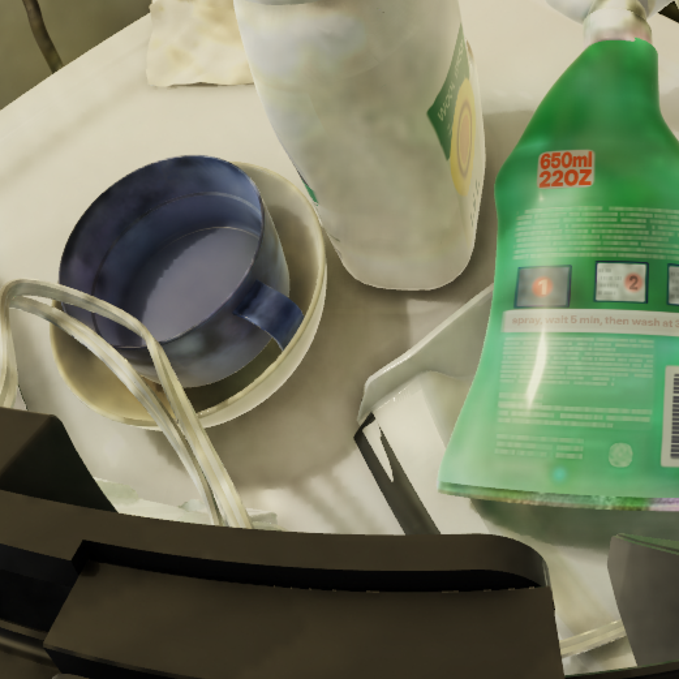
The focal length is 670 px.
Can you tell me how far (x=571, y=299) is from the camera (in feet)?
0.733

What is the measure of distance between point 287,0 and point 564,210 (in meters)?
0.125

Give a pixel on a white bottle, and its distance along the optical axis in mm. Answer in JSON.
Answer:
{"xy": [395, 193], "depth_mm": 256}

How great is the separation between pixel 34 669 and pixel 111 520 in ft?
0.041

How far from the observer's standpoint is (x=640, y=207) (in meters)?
0.220

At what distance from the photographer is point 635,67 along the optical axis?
0.785ft

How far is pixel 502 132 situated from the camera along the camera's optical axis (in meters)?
0.359

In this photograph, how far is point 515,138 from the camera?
0.354 metres

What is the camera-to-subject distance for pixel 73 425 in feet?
1.127

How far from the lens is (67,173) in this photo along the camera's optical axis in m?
0.447

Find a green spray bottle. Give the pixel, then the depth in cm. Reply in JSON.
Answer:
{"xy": [581, 321], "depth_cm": 22.0}

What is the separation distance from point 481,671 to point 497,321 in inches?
8.51

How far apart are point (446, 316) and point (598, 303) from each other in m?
0.105

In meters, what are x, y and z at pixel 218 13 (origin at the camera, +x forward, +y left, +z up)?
(0.478, 0.103, 0.250)

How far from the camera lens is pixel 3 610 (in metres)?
0.050

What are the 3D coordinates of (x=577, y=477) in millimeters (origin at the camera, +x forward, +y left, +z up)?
(207, -75, -48)
